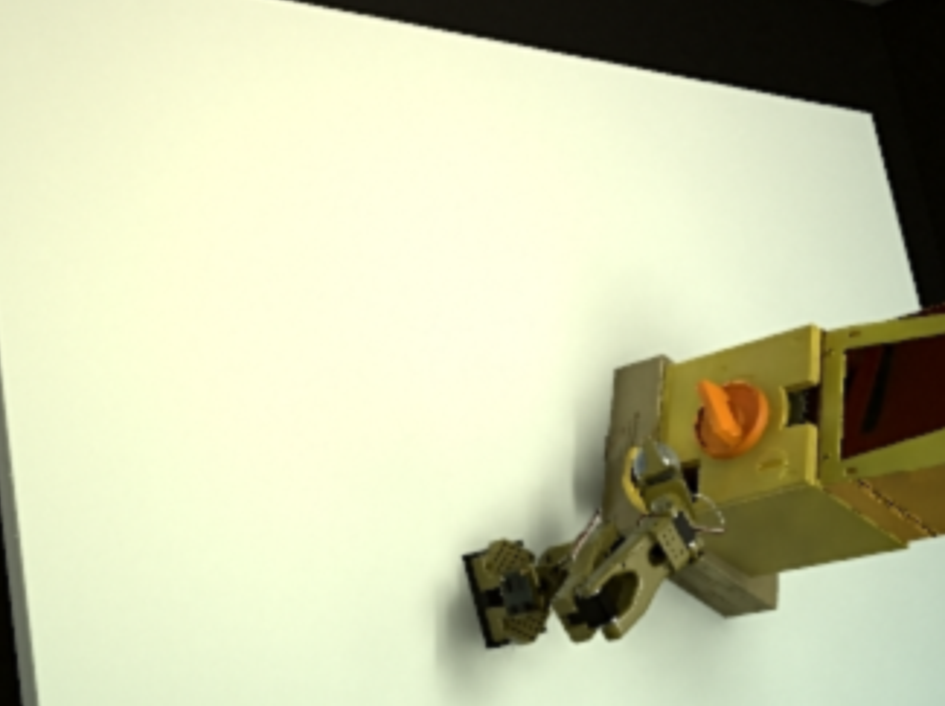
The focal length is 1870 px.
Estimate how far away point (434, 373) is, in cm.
203.1
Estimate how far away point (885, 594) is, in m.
2.461
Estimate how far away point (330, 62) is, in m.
2.076
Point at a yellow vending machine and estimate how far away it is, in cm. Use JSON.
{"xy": [934, 384], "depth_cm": 189.6}
